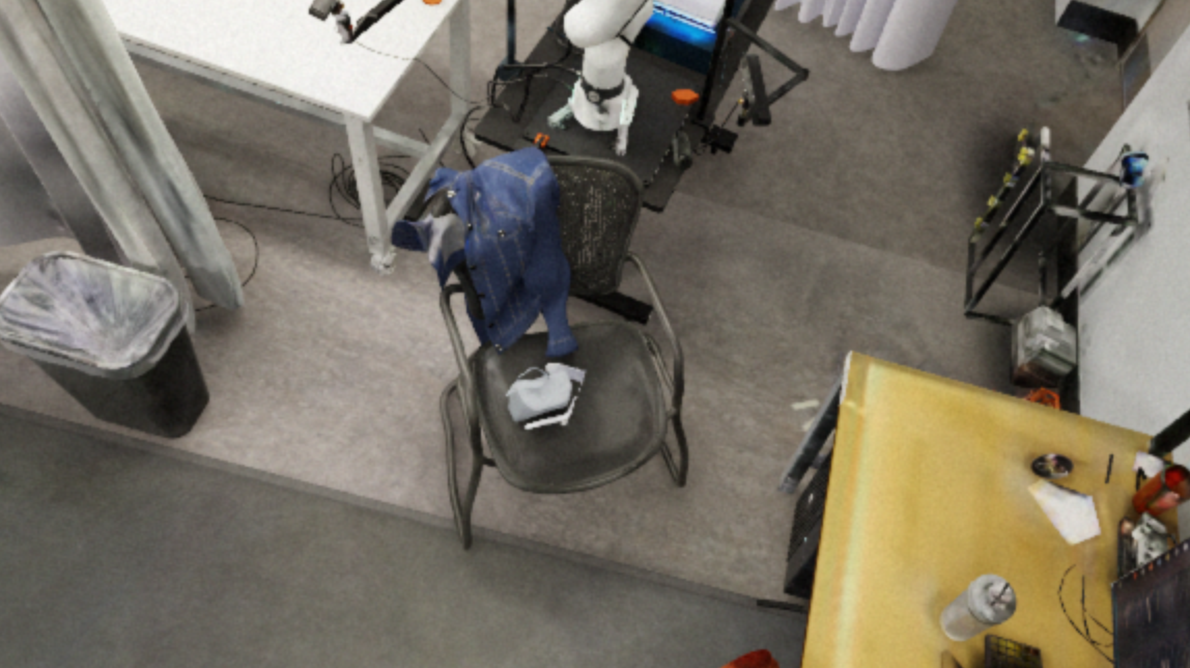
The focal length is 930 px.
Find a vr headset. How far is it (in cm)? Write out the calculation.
Position in the image: (542, 391)
Edge pixels: (510, 400), (584, 375)
Apparent size = √((584 − 510)² + (400 − 375)²) = 78 px
True size ≈ 21.2 cm
Distance from the camera = focal length × true size ÷ apparent size = 930 × 21.2 ÷ 78 = 252.8 cm
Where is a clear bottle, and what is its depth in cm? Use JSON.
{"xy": [962, 621], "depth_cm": 197.9}
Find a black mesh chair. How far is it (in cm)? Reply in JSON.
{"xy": [637, 424], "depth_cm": 253.5}
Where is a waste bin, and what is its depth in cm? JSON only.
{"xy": [108, 343], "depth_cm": 253.1}
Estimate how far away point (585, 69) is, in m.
2.479
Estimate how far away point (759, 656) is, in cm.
169.5
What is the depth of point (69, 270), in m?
2.453
